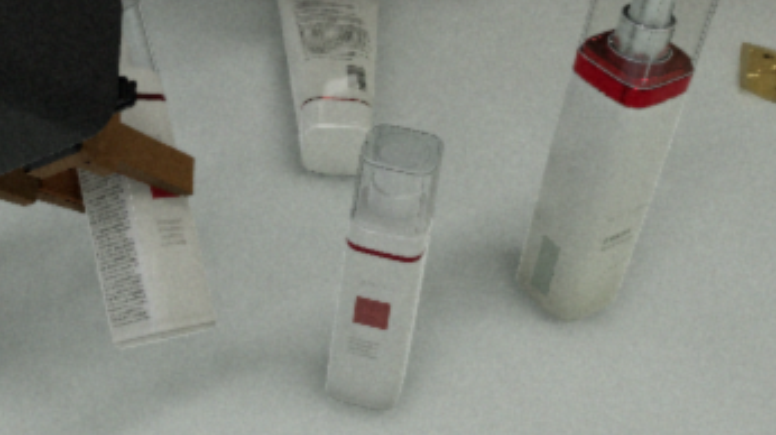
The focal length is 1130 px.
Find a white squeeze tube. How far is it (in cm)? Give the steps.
Pixel: (326, 48)
Edge pixels: (287, 54), (376, 54)
Span in the image = 376 - 287 = 89 px
Actual span ~ 4.8 cm
Depth = focal length * actual span / span in the image = 1130 * 4.8 / 89 = 60.9 cm
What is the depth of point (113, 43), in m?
0.300
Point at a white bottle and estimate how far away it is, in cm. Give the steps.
Pixel: (373, 276)
Edge pixels: (336, 303), (414, 316)
Span in the image = sqrt((414 - 336)**2 + (316 - 303)**2) = 79 px
Actual span ~ 2.9 cm
Depth = focal length * actual span / span in the image = 1130 * 2.9 / 79 = 41.5 cm
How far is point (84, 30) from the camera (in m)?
0.292
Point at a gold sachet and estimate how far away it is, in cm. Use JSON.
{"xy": [770, 70], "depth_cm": 67.5}
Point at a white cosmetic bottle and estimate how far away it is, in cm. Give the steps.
Pixel: (142, 265)
Edge pixels: (96, 259), (196, 238)
Span in the image = sqrt((196 - 96)**2 + (259 - 238)**2) = 102 px
Actual span ~ 3.5 cm
Depth = focal length * actual span / span in the image = 1130 * 3.5 / 102 = 38.8 cm
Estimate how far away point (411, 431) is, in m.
0.444
